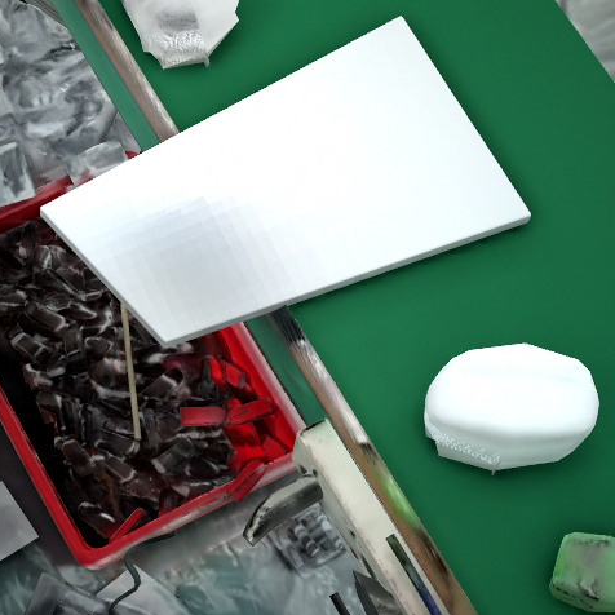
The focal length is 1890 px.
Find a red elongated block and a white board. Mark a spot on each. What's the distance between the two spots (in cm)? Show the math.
Red elongated block: at (212, 417), depth ≈ 180.9 cm
White board: at (357, 194), depth ≈ 136.5 cm
Difference in the image plane ≈ 21.3 cm
Depth difference = 180.9 − 136.5 = 44.4 cm
Straight-line distance = √(difference in the image plane² + depth difference²) = √(21.3² + 44.4²) = 49.2 cm
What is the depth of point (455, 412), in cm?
126.6
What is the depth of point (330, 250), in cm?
134.7
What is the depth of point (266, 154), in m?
1.372
